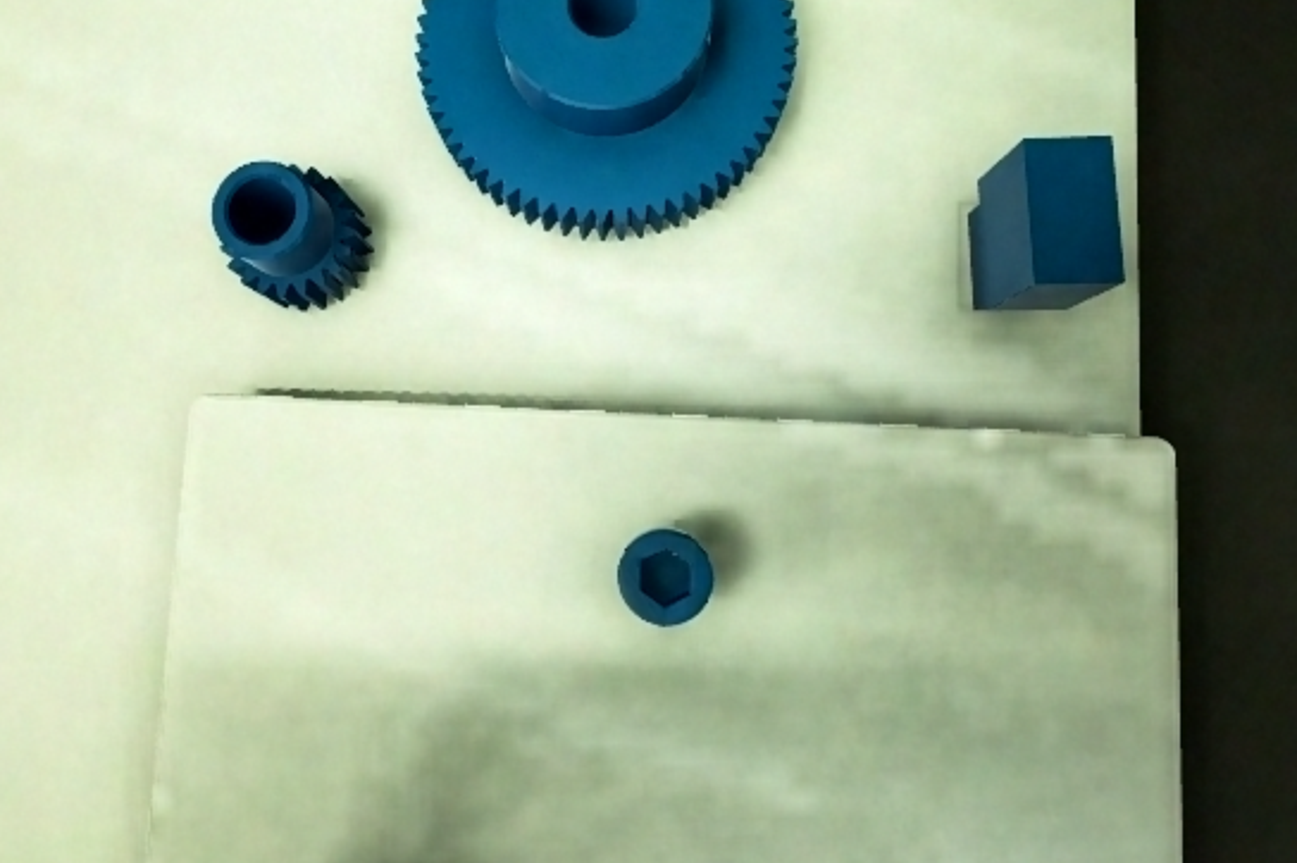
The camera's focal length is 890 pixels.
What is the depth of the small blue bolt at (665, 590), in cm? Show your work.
Physical size ≈ 1.3 cm
Edge pixels: (665, 527), (665, 626)
Size in pixels = 626 − 527 = 99 px
Distance = focal length × physical size / size in pixels = 890 × 1.3 / 99 = 11.7 cm
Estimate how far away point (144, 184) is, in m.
0.158
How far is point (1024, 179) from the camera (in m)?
0.124
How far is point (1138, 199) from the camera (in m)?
0.155
